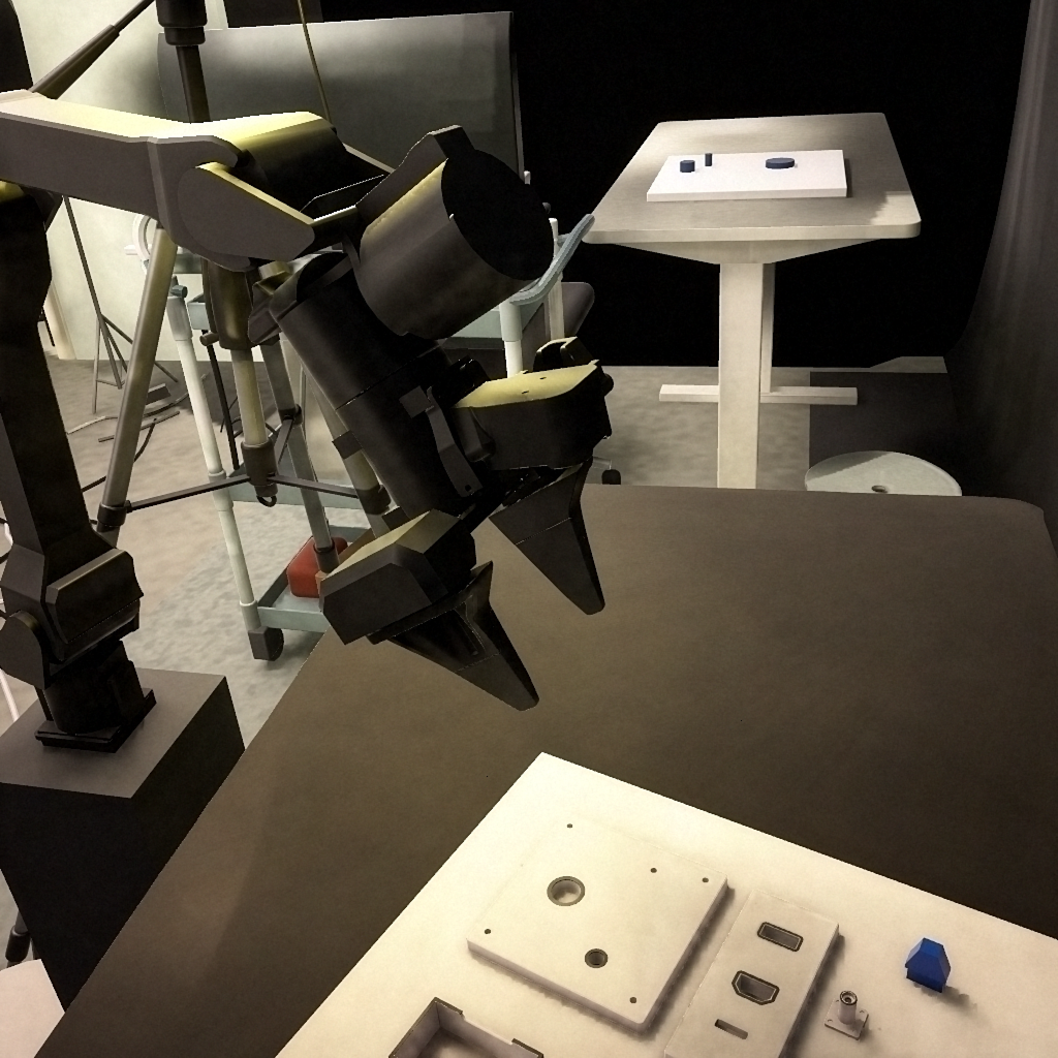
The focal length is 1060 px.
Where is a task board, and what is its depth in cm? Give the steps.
Position in the image: (720, 181)
Edge pixels: (655, 179), (844, 173)
Span in pixels = √((844 − 655)² + (179 − 173)²) = 189 px
True span ≈ 37.8 cm
Depth = focal length × true span / span in pixels = 1060 × 37.8 / 189 = 212.0 cm
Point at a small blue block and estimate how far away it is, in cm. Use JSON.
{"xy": [929, 965], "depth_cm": 53.9}
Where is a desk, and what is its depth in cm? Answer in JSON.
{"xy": [885, 192], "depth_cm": 202.4}
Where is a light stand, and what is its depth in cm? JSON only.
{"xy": [221, 297], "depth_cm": 105.8}
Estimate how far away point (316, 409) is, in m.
1.98
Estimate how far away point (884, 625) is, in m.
0.84
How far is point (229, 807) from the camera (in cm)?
71.4
